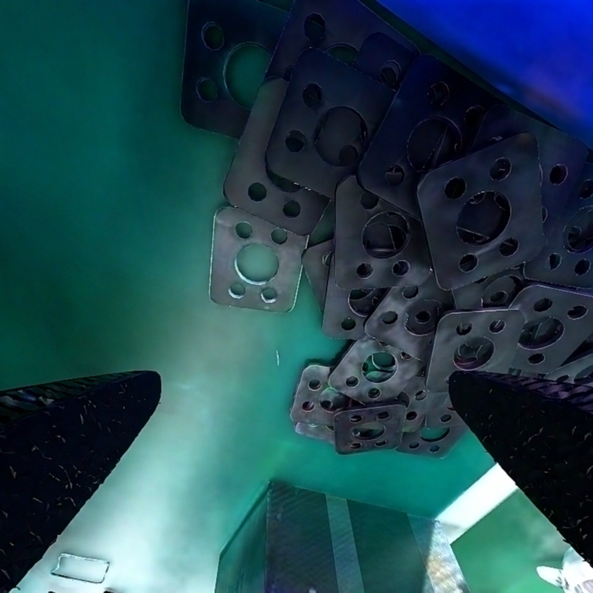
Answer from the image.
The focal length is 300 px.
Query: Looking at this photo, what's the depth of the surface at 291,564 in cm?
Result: It's 21.6 cm away.
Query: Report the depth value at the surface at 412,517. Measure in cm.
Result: 29.4 cm.
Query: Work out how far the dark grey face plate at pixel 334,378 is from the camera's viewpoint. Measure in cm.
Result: The depth is 20.0 cm.
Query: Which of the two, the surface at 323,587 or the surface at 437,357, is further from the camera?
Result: The surface at 323,587.
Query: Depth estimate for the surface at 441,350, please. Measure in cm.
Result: I'd estimate 17.6 cm.
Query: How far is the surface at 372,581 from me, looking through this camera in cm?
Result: Its depth is about 23.0 cm.
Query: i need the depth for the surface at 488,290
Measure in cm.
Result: About 16.8 cm from the camera.
